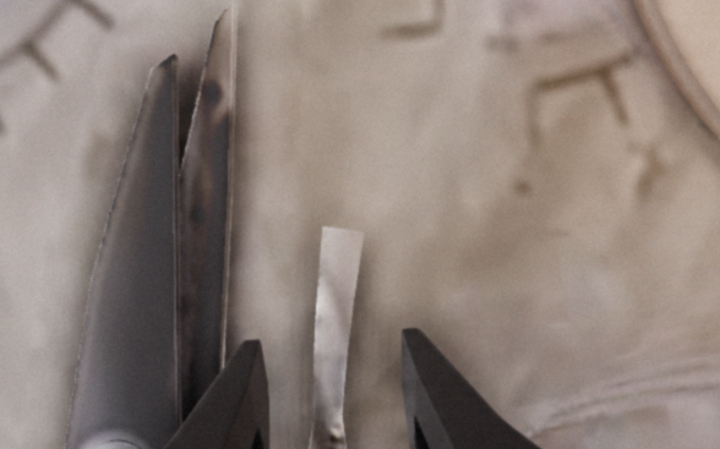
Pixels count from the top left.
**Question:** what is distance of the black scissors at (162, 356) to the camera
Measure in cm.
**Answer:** about 11.3 cm

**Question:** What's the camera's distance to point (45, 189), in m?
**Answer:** about 0.116 m

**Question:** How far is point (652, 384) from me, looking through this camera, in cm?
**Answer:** about 12.7 cm

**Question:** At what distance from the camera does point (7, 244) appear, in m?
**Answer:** about 0.117 m

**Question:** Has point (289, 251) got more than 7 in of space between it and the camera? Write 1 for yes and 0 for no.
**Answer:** 0

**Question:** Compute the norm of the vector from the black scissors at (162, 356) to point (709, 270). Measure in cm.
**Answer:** about 10.6 cm

